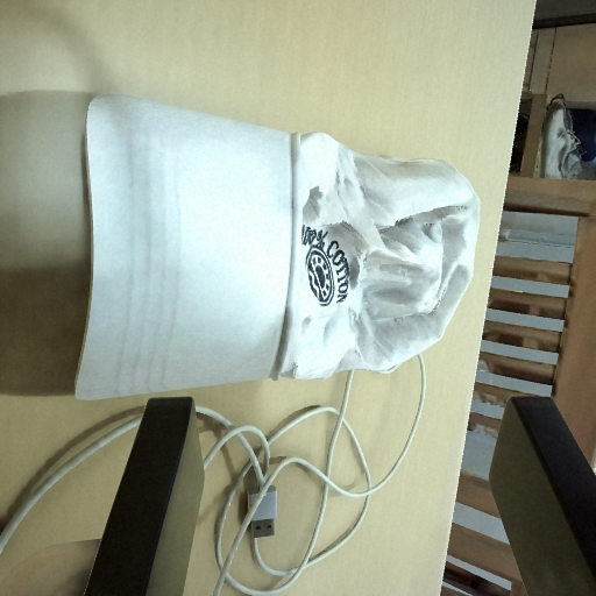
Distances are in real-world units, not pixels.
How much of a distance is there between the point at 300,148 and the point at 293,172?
0.078 ft

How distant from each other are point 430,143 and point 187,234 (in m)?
0.296

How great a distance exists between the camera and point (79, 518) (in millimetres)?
220

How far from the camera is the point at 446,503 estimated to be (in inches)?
23.45

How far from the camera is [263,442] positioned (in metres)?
0.291

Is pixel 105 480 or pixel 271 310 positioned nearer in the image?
pixel 271 310

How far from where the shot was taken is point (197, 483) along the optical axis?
0.095 meters

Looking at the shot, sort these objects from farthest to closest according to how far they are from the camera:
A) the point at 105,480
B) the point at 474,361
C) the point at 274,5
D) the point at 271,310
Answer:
the point at 474,361 > the point at 274,5 > the point at 105,480 > the point at 271,310

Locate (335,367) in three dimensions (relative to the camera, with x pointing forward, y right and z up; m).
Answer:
(0.285, 0.019, -0.036)

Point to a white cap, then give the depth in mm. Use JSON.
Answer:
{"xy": [347, 252], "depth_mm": 258}

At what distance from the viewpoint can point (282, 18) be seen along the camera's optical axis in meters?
0.263

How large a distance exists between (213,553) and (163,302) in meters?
0.184

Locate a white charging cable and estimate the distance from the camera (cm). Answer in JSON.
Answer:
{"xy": [264, 494], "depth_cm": 29.5}

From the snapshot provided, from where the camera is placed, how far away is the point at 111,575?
6.5 centimetres

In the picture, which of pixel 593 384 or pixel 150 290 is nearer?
pixel 150 290

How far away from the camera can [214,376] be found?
8.09 inches

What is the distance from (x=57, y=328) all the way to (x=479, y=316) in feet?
1.525

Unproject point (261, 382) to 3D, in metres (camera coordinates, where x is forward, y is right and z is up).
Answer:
(0.299, -0.020, -0.045)

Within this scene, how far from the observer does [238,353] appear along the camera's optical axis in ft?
0.647
